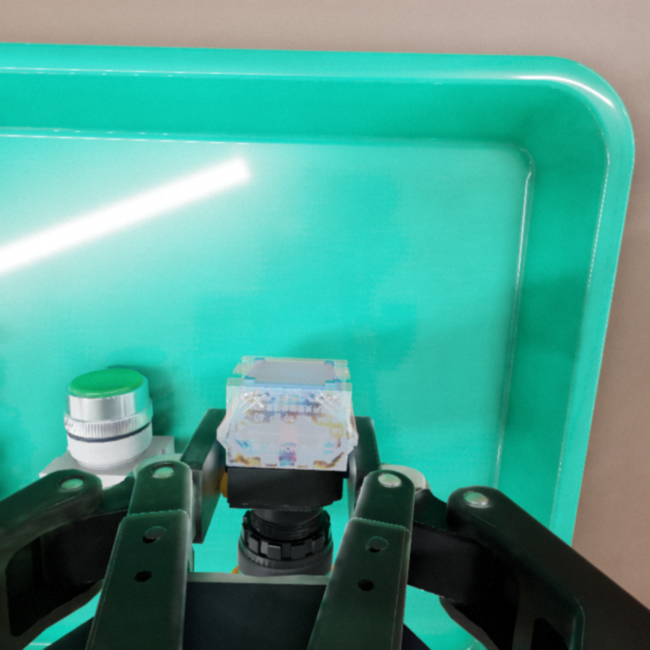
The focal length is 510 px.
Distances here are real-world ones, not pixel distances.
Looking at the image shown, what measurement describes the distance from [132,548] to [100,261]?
0.408 feet

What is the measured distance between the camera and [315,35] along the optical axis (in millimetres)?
166

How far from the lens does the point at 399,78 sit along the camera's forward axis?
14.4cm

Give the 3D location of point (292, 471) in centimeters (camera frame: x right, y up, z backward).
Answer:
(-0.9, -4.0, -13.8)

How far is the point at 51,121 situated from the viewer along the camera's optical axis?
0.165 meters

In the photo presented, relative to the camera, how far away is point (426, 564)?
0.110 meters

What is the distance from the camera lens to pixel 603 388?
19.6 centimetres

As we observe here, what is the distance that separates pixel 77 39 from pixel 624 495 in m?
0.264

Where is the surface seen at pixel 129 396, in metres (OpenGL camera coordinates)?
(-0.065, -0.024, -0.169)

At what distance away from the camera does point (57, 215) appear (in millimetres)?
177

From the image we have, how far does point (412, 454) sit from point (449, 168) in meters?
0.107

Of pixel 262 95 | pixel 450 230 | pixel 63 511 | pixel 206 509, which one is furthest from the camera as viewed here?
pixel 450 230

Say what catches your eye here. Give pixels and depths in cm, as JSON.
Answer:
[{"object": "button", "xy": [272, 459], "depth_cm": 13.8}]

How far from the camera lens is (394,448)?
198 mm

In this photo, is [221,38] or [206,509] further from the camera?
[221,38]

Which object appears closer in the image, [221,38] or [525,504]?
[221,38]

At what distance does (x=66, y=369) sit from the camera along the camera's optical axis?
0.191m

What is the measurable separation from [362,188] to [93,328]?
110 millimetres
